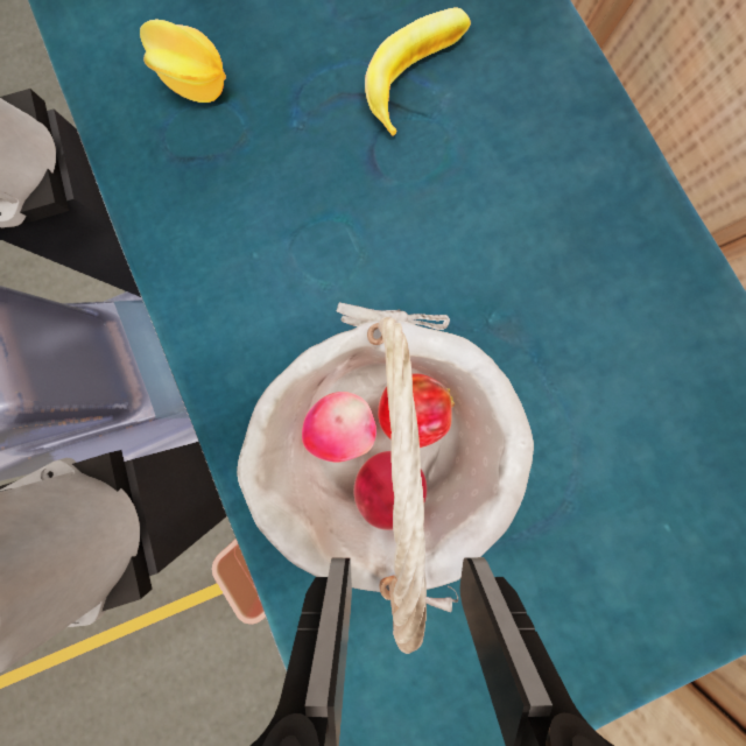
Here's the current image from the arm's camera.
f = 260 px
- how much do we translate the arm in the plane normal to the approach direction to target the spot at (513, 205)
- right: 0.173 m, up: 0.220 m
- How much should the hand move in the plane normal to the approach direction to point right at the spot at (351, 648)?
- left: 0.038 m, down: 0.288 m
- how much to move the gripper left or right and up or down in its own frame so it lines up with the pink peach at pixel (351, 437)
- left: 0.033 m, down: 0.025 m
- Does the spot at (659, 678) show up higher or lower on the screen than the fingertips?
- lower
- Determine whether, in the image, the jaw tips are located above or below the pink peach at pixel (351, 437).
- below
